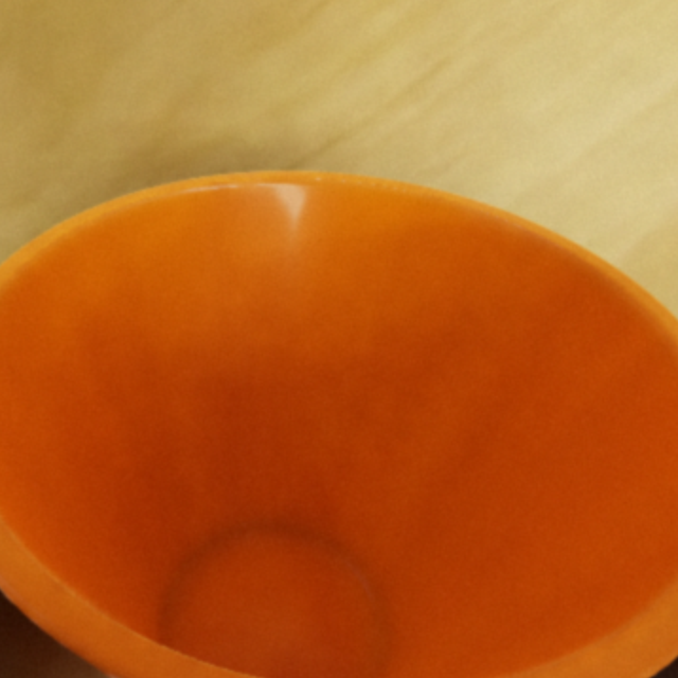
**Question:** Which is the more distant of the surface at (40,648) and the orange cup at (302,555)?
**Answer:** The orange cup at (302,555)

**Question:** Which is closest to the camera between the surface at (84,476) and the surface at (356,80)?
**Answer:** The surface at (84,476)

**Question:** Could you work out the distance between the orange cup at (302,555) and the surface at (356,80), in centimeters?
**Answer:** 10.0 cm

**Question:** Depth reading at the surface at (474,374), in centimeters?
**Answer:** 8.8 cm

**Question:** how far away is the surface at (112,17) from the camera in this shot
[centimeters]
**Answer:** 9.7 cm

